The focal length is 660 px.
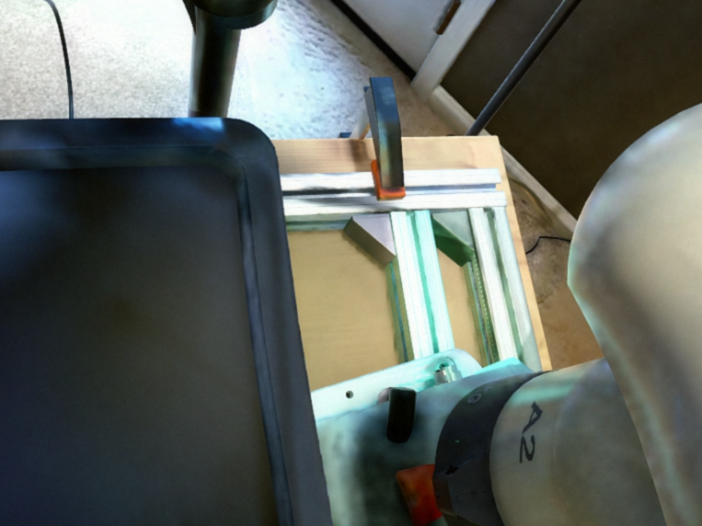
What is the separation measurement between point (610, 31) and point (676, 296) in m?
1.074

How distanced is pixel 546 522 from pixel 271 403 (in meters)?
0.139

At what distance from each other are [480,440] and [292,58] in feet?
4.195

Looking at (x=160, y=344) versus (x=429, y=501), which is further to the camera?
(x=429, y=501)

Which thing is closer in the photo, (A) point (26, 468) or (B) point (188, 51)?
(A) point (26, 468)

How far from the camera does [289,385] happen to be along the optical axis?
0.293m

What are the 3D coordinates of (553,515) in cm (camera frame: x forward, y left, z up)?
(30.6, -9.1, -11.3)

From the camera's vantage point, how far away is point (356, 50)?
1.547m

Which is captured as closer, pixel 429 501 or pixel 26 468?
pixel 26 468

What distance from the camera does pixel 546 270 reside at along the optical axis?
148.8 cm

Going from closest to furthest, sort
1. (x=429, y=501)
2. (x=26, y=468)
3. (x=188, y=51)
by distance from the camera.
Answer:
(x=26, y=468)
(x=429, y=501)
(x=188, y=51)

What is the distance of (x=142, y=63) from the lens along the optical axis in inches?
55.22

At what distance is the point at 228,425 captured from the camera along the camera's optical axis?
29.2cm

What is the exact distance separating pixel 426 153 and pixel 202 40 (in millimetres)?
370

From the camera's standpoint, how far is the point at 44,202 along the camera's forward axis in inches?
11.81

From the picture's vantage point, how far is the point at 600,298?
0.624ft

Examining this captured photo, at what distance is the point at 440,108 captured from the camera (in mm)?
1525

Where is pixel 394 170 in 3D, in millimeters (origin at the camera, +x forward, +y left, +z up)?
(549, -36, 77)

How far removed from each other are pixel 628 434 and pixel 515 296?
282 mm

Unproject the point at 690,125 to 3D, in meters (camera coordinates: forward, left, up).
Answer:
(0.184, -0.094, 0.038)

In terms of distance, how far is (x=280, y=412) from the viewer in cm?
28.9

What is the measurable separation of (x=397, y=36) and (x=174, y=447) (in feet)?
4.435

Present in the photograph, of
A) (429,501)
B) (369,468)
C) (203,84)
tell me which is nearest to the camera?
(203,84)
